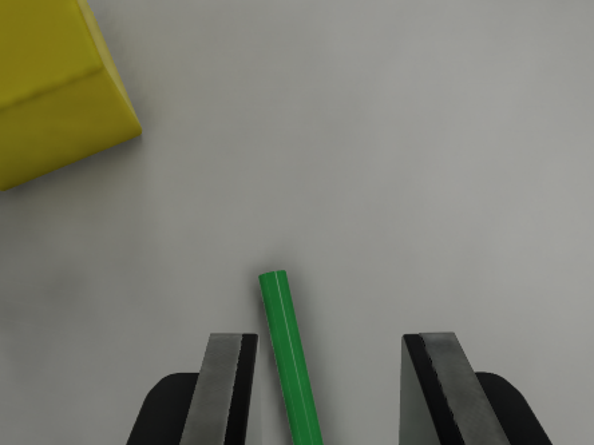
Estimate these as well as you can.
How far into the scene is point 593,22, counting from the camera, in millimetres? About 235mm.
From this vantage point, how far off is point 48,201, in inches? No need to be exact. About 9in.
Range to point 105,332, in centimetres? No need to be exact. About 21cm.
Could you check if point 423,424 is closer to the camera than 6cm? Nope.
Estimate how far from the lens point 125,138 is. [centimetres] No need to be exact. About 22cm.
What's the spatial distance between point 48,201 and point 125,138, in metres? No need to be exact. About 0.03m.
